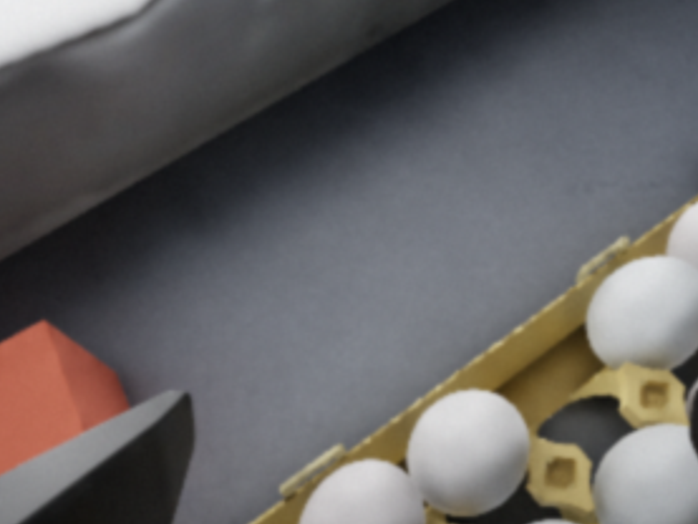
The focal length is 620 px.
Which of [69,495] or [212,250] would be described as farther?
[212,250]

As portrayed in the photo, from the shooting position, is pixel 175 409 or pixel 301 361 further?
pixel 301 361

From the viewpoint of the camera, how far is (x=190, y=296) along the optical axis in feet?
0.952

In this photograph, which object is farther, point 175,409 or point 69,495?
point 175,409

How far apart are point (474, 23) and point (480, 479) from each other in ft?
0.873

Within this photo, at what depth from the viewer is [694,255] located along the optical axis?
22.1cm

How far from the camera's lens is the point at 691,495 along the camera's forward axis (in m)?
0.173

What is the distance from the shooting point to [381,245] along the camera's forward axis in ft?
0.951

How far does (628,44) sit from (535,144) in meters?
0.090

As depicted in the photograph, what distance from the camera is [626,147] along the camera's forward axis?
11.78 inches

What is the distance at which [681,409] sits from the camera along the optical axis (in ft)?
0.668

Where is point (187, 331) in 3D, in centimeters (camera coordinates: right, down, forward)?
(-7.1, 3.1, 28.1)

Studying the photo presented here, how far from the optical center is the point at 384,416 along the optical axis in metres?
0.251

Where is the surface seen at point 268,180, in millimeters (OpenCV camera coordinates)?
(-40, -42, 317)

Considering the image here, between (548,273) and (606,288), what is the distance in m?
0.049

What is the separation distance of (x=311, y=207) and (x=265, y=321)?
0.062 meters

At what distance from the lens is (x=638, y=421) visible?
0.676 feet
